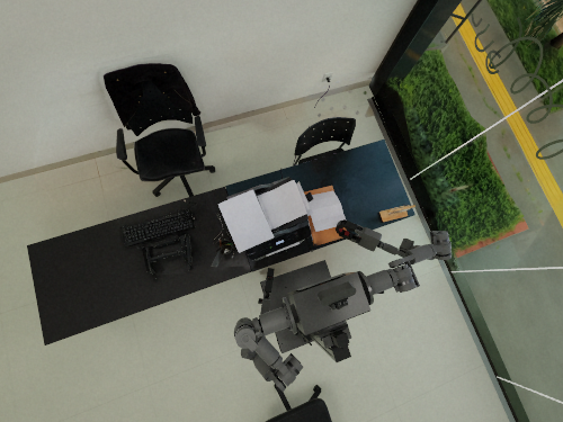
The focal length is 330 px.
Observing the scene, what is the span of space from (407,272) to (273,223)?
0.770 metres

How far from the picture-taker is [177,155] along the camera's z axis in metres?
2.461

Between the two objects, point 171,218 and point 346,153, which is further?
point 346,153

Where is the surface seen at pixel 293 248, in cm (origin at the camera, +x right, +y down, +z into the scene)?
(7.9, 24.2, 216.1)

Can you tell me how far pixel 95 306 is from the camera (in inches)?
78.86

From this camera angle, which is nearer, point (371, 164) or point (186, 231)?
point (186, 231)

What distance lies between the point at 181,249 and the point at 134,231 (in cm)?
30.6

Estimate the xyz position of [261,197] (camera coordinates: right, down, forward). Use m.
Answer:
(-0.114, -0.081, 1.927)

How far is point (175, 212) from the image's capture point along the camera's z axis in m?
2.151

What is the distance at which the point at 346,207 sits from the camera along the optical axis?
88.47 inches

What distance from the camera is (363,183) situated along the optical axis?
2.293 m

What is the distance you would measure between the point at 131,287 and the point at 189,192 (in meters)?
1.014

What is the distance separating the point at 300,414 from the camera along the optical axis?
2.197m

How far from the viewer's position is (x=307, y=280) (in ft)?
8.077

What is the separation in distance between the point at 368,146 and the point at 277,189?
34.12 inches

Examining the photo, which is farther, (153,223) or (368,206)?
(368,206)

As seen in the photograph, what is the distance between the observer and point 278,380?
1.552m
